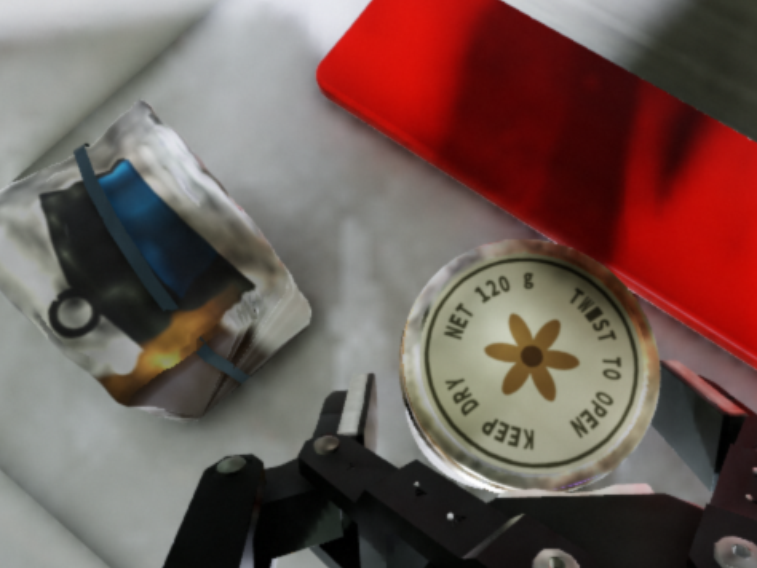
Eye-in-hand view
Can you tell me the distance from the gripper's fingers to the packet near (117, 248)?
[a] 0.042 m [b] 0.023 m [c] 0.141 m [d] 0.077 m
[c]
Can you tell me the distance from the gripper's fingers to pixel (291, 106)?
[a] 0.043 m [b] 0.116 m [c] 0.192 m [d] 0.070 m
[c]
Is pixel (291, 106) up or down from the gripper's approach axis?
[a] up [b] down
[a]
